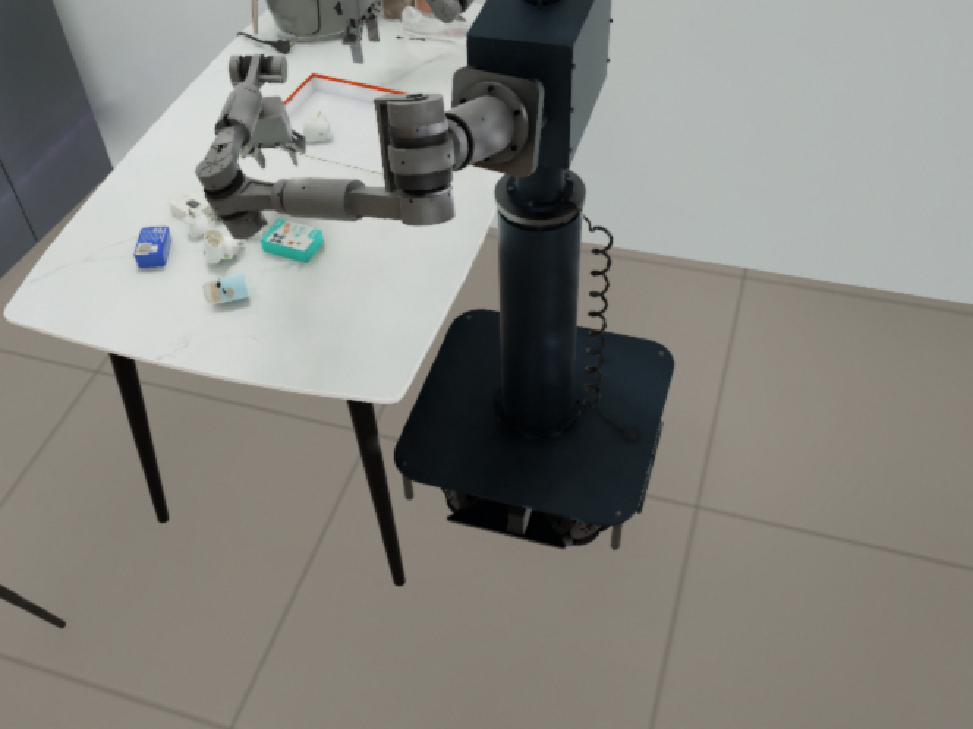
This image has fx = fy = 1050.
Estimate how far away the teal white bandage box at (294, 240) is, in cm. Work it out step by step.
Physical span ≈ 10.7 cm
Edge pixels: (265, 233), (319, 247)
Span in pixels = √((319 − 265)² + (247 − 233)²) = 56 px
Depth = focal length × physical span ÷ span in pixels = 1050 × 10.7 ÷ 56 = 200.6 cm
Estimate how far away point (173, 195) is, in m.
2.15
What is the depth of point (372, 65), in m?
2.42
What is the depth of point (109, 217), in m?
2.11
